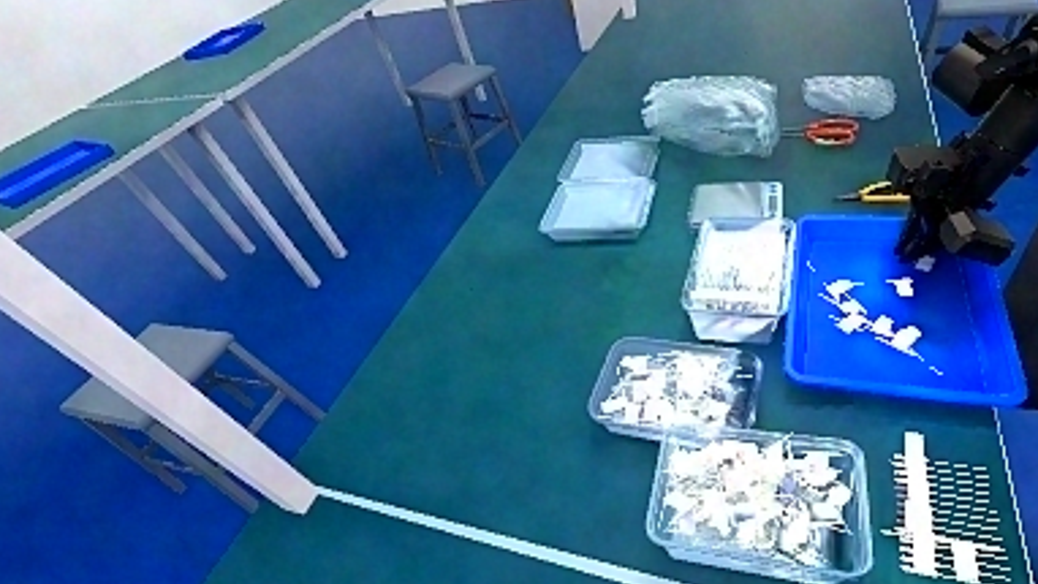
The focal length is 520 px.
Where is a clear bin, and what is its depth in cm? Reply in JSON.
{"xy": [724, 330], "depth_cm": 63.1}
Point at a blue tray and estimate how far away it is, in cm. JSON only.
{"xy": [974, 368], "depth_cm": 56.0}
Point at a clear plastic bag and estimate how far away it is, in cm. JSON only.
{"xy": [729, 123], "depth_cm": 84.8}
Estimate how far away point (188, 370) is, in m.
1.39
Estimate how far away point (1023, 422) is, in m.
0.78
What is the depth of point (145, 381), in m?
0.43
